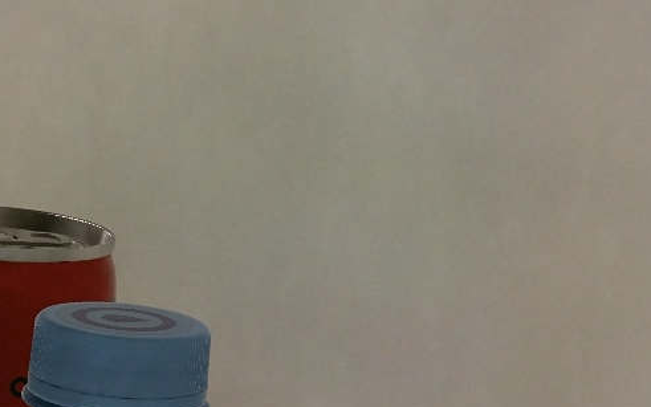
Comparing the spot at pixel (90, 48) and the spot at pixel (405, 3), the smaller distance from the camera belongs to the spot at pixel (405, 3).
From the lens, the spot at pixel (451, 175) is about 27.3 inches away.
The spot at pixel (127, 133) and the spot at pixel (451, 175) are 8.3 inches apart.
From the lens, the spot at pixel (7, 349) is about 22.2 inches away.
